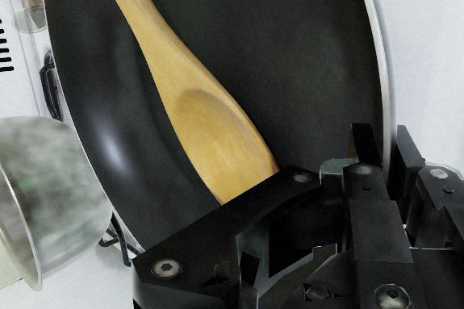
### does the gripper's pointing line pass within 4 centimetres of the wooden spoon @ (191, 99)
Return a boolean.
False

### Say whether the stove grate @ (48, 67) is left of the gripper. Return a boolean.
True

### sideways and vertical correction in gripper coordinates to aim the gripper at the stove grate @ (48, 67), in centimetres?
30.5 centimetres left and 5.1 centimetres down

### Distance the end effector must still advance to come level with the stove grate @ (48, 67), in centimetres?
29.6 centimetres

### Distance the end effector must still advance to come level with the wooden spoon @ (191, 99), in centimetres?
6.9 centimetres

